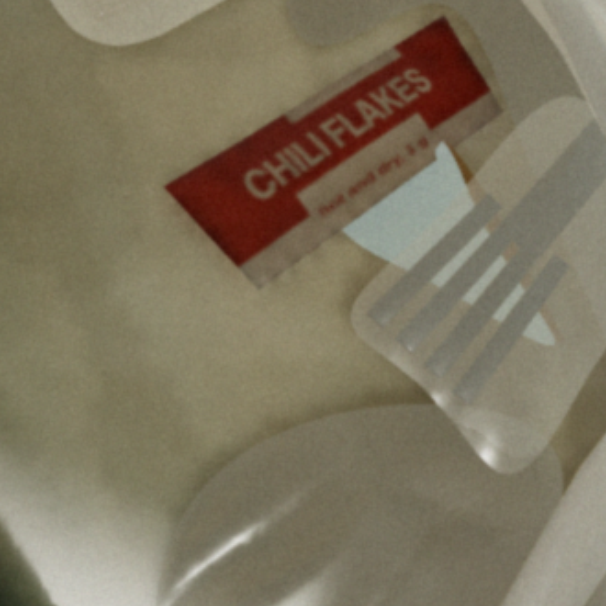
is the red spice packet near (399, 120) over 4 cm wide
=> no
